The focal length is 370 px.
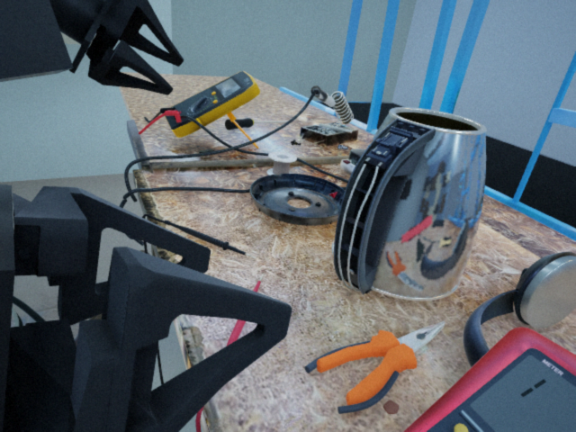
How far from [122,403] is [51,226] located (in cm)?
6.6

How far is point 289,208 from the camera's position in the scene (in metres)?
0.594

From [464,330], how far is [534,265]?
0.366 feet

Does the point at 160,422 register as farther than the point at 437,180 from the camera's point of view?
No

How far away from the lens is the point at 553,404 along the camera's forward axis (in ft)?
0.716

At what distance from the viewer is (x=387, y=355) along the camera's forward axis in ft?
1.128

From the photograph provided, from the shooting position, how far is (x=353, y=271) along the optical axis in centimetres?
40.5

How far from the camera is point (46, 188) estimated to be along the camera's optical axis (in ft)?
0.589

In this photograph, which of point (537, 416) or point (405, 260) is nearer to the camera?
point (537, 416)

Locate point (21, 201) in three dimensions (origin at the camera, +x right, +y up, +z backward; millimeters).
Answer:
(-108, 6, -151)

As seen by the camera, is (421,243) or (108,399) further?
(421,243)

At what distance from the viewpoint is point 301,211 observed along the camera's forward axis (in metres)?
0.595

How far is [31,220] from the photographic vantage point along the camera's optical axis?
0.410 ft

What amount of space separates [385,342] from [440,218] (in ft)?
0.443

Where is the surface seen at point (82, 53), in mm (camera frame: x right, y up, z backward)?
(-215, 170, -392)

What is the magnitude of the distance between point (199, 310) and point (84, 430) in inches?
1.58

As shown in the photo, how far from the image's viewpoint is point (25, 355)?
0.127 metres
